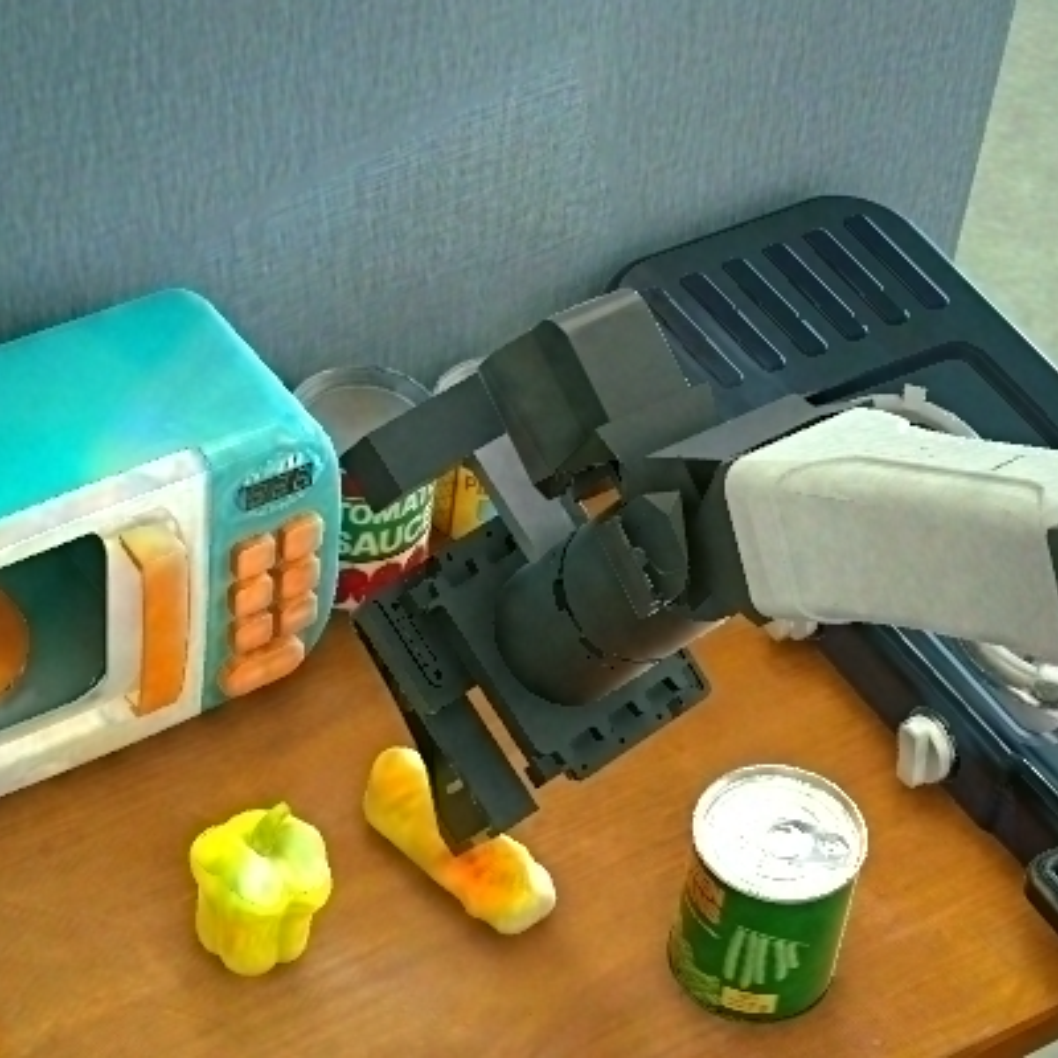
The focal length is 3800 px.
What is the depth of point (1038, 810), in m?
1.56
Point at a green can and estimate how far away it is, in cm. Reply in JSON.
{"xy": [768, 892], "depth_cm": 145.9}
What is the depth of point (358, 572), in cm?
161.9
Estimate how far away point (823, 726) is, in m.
1.63
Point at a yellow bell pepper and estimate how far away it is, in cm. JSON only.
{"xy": [281, 871], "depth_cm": 146.0}
